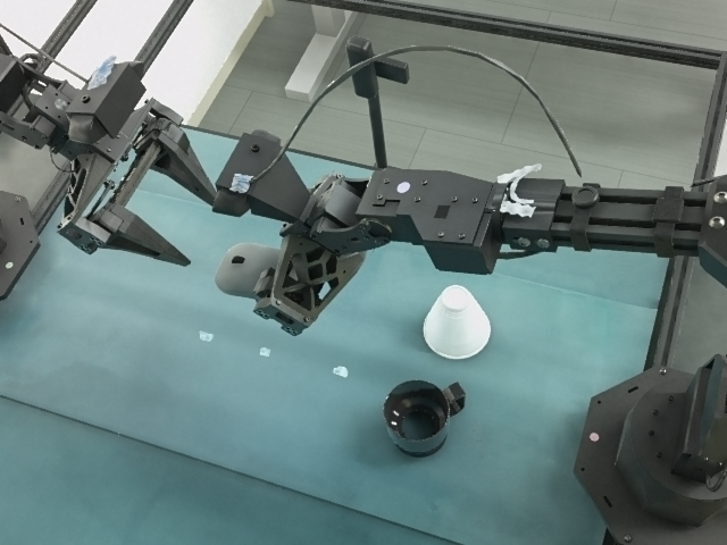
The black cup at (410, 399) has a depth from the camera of 38.3 in.
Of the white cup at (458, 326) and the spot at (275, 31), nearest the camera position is the white cup at (458, 326).
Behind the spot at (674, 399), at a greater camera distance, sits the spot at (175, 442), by 6.5 in.
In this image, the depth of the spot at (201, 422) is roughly 39.9 in.
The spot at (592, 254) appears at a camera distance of 42.4 in.
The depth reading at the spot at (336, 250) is 27.5 in.
